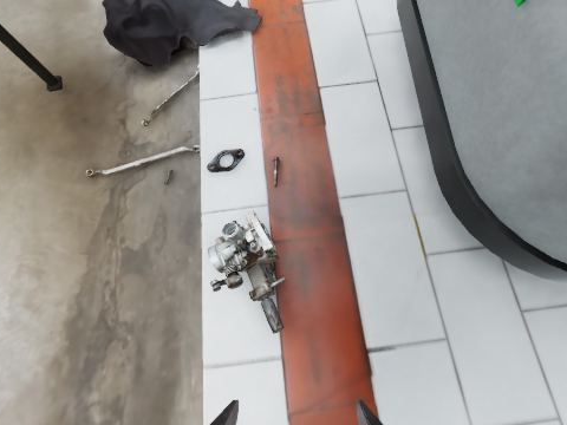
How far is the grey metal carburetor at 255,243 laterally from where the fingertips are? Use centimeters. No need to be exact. Something like 5 centimeters to the left.
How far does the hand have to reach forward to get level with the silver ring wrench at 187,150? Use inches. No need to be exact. 13 inches or so.
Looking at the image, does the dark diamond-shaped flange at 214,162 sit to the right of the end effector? No.
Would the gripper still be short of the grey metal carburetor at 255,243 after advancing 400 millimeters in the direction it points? No.
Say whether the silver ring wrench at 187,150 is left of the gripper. Yes.
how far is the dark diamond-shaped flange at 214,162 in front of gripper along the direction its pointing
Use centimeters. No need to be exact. Still 28 centimeters.
